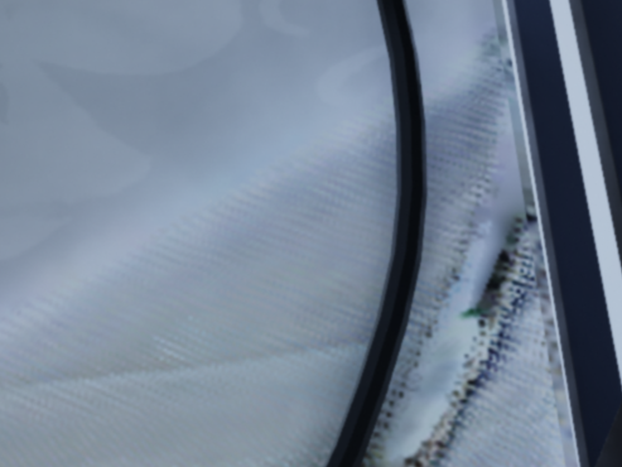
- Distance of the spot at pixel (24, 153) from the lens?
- About 0.336 m.
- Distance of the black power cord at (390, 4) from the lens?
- About 0.320 m.
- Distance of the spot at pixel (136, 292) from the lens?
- About 0.310 m.
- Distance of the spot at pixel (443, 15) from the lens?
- About 0.368 m.
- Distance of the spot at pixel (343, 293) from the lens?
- About 0.310 m.
